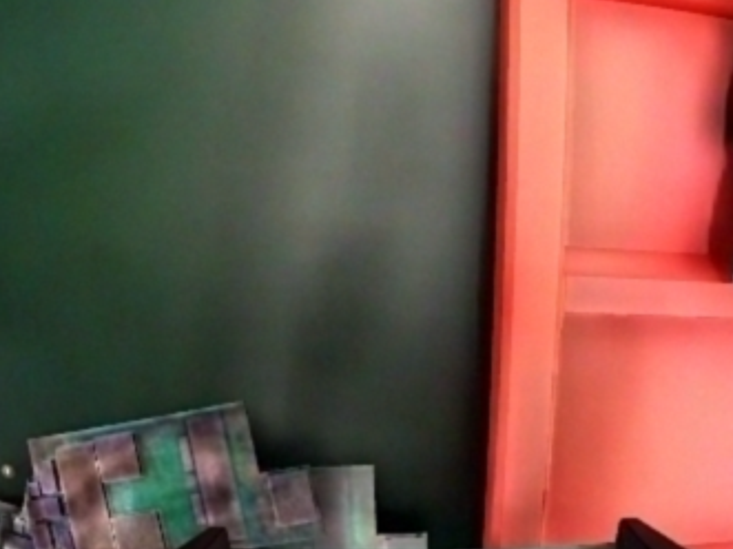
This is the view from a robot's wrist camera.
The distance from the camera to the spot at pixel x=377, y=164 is 6.3 inches.
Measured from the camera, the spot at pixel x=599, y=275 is 5.7 inches away.
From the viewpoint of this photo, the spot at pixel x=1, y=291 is 6.6 inches away.
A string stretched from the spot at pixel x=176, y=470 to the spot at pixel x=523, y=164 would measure 4.6 inches.
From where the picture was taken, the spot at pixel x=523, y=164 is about 5.3 inches away.
